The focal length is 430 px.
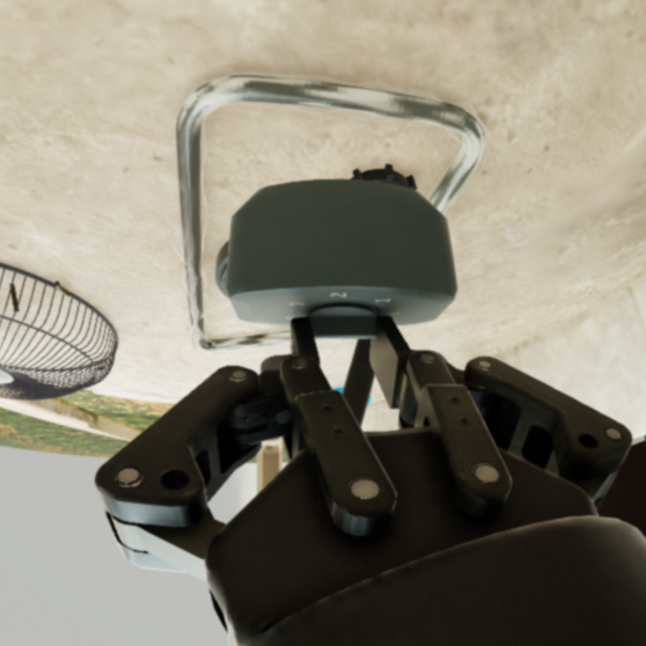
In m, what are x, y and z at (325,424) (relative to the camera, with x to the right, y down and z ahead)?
(0.001, 0.022, 0.092)

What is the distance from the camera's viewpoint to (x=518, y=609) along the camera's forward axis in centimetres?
3.2

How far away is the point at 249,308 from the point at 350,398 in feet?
0.472

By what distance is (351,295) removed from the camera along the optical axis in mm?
151

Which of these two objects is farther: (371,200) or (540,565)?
(371,200)

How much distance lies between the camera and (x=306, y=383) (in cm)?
11.5

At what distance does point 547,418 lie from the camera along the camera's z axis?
0.107 m

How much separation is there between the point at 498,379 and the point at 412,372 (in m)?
0.026

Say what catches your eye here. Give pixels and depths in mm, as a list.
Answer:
- fan stand [173, 146]: 189 mm
- dark grey switch box [347, 241]: 150 mm

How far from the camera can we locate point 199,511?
3.06 inches

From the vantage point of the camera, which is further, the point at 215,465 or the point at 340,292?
the point at 340,292

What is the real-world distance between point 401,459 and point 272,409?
44mm

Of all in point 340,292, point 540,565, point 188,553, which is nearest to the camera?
point 540,565

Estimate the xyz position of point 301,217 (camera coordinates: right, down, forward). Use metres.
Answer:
(-0.008, -0.039, 0.153)

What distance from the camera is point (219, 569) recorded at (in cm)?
6.4

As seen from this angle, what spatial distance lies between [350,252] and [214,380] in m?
0.066

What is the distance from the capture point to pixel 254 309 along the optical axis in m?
0.164

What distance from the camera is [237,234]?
158 millimetres
